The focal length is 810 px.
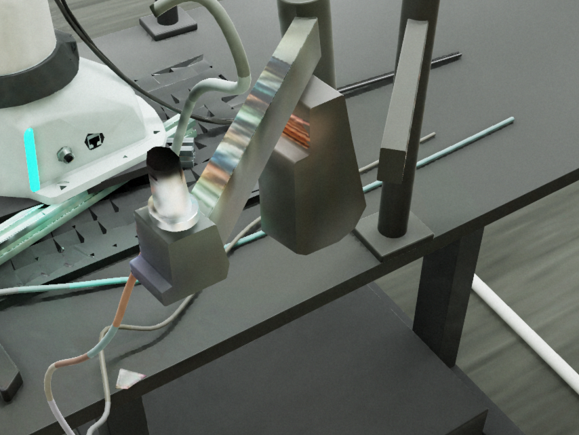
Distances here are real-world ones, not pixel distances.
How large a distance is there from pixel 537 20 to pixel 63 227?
30.48 inches

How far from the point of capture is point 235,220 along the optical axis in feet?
1.260

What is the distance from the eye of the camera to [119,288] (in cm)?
82.3

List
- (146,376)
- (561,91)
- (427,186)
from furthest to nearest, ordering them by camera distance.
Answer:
(561,91) → (427,186) → (146,376)

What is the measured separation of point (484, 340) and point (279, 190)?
1.616 metres

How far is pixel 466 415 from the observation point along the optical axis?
1517 mm

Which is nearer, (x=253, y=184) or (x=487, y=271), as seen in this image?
(x=253, y=184)

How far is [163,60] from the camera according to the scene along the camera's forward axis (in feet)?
3.773

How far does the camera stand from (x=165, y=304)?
36.3 cm

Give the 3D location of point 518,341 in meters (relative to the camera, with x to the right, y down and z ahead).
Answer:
(0.570, 0.306, 2.024)

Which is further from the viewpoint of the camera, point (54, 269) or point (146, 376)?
point (54, 269)

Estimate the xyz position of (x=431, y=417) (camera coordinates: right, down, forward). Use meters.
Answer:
(0.264, 0.372, 1.513)

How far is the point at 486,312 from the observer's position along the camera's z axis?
6.861ft

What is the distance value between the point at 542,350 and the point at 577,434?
0.711 ft

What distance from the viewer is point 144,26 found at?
1.201 metres

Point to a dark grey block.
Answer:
(9, 383)

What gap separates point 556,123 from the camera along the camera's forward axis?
40.63 inches

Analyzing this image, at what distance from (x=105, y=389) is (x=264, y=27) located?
0.689 metres
